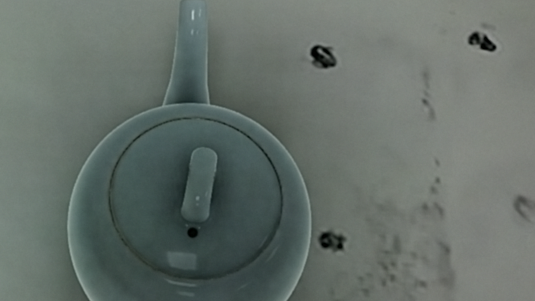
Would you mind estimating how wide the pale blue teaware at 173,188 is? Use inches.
That'd be about 1.8 in.
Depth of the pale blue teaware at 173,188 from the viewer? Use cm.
Approximately 20.7 cm.
